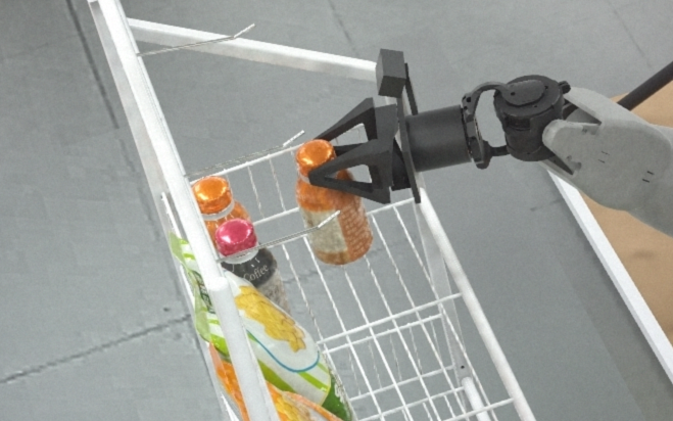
Where along the depth axis is the snack rack at (150,134), counting from the camera?
roughly 2.31 m

How far is the spot at pixel (280,309) located from the snack rack at (150,134)?
roughly 0.51 m

In the actual world, the spot at pixel (550,199) is how far from the spot at pixel (584,78)?
roughly 0.28 m

Which is farther out, the spot at pixel (280,309) or the spot at pixel (550,199)?
the spot at pixel (550,199)

Could you estimate how far the spot at pixel (345,41) is from the camera?
roughly 4.81 m

How much distance lies between the spot at pixel (512,196) and the spot at pixel (45,268), point to point?
roughly 0.71 m

